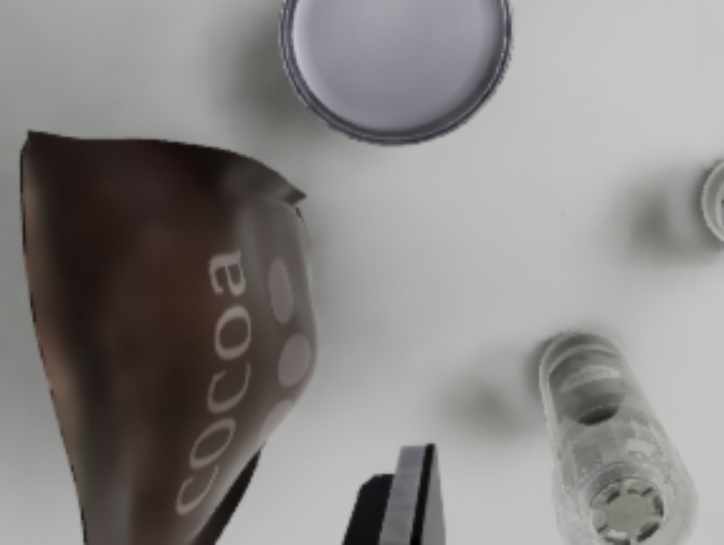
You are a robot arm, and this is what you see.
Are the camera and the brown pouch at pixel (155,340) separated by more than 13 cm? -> yes
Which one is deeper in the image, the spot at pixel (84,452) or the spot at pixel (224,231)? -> The farther one is the spot at pixel (224,231).
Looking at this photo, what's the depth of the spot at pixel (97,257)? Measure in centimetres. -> Close to 21.9 cm.
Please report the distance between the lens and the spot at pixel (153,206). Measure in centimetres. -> Depth: 23.9 cm.
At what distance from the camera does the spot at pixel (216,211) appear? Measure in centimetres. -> I'd say 26.0 cm.
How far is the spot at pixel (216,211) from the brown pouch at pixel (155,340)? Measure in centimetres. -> Just about 4.8 cm.
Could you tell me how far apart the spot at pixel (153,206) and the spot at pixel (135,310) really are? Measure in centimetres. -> 3.1 cm
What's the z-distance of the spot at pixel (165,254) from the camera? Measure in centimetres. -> 23.8 cm or so.
